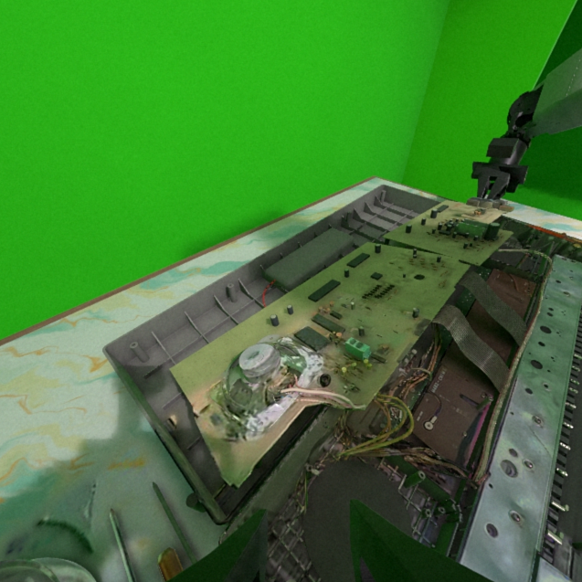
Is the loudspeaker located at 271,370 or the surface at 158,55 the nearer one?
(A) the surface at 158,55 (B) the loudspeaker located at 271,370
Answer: (B) the loudspeaker located at 271,370
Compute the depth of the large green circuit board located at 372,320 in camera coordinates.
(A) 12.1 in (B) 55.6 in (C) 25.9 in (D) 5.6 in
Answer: (A) 12.1 in
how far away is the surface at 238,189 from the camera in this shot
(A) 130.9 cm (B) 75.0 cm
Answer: (B) 75.0 cm
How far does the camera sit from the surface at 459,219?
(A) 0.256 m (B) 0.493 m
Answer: (B) 0.493 m
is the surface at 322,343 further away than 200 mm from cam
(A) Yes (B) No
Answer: (A) Yes
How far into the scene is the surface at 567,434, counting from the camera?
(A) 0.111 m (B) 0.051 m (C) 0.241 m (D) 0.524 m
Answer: (C) 0.241 m
